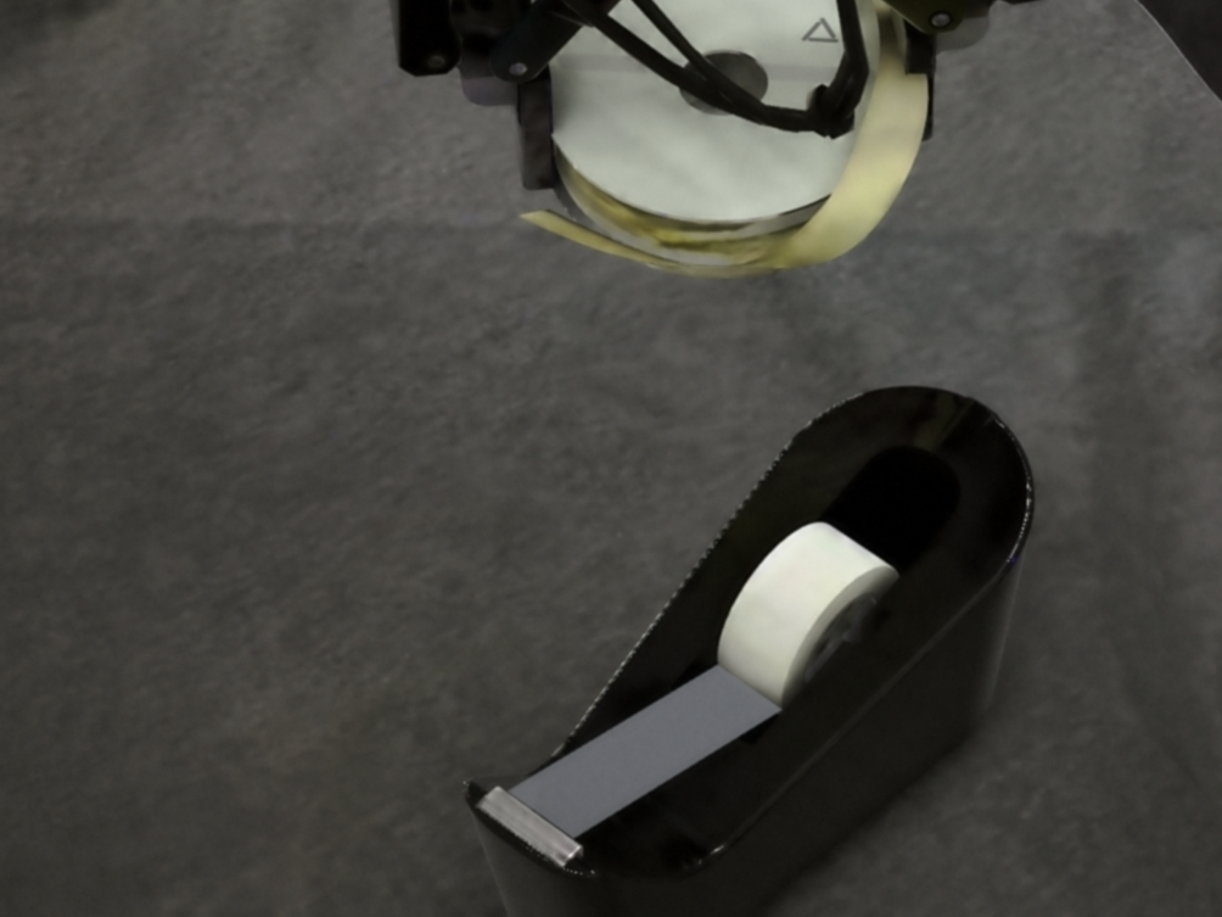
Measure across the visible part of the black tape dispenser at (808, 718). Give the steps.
Actual size ≈ 7.1 cm
Edges: (676, 592), (893, 799)
Size in the image = √((893 − 676)² + (799 − 592)²) = 300 px
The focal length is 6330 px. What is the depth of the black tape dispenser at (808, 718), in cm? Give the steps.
Depth = focal length × actual size / size in the image = 6330 × 7.1 / 300 = 149.8 cm
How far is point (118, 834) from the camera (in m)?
1.438
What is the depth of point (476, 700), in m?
1.465
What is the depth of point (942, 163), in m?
1.574
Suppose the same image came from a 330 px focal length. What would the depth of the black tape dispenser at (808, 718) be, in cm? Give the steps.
Depth = focal length × actual size / size in the image = 330 × 7.1 / 300 = 7.8 cm
